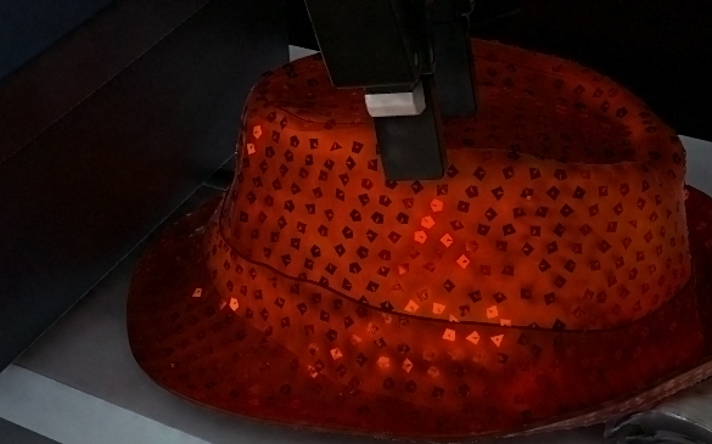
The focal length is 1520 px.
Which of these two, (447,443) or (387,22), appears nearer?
(387,22)

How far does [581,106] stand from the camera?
61.9cm

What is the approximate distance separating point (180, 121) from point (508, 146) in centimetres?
17.9

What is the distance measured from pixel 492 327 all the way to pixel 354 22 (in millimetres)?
148

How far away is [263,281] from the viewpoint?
23.17 inches

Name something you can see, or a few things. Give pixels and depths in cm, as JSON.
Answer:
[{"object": "red hat", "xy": [399, 315], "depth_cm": 56.7}]

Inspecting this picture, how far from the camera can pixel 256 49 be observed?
73.9 centimetres

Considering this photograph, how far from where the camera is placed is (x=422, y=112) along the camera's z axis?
51.0 centimetres

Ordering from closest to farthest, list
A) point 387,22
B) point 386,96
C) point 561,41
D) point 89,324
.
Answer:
point 387,22 → point 386,96 → point 89,324 → point 561,41

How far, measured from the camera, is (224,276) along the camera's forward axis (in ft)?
1.992

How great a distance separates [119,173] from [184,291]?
63 millimetres

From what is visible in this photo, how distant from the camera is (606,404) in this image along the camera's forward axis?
54.8cm

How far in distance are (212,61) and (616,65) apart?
186 mm

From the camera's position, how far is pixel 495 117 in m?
0.586

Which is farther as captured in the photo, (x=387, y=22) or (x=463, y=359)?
(x=463, y=359)

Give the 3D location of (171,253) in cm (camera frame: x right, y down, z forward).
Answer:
(-8.0, 1.4, 65.2)

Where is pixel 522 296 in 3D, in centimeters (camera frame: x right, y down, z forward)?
(6.1, 2.7, 55.8)

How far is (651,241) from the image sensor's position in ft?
1.873
